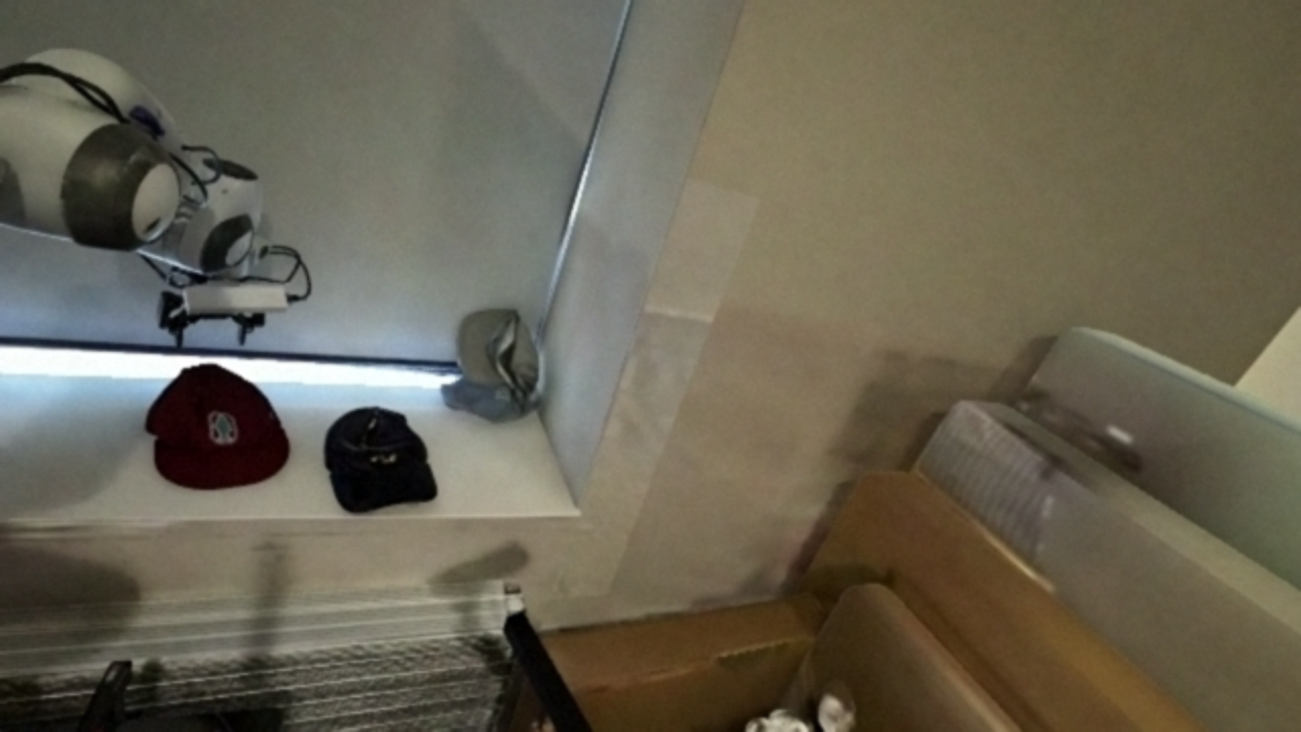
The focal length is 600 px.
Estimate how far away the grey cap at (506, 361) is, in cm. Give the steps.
Actual size ≈ 19.1 cm
Edges: (457, 361), (538, 361)
Size in pixels = 538 − 457 = 81 px
Depth = focal length × actual size / size in pixels = 600 × 19.1 / 81 = 141.5 cm
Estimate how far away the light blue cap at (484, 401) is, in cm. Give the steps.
Actual size ≈ 20.9 cm
Edges: (441, 394), (536, 410)
Size in pixels = √((536 − 441)² + (410 − 394)²) = 96 px
Depth = focal length × actual size / size in pixels = 600 × 20.9 / 96 = 130.6 cm
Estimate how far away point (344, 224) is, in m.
1.137
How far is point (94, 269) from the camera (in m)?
0.999
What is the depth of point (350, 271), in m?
1.185
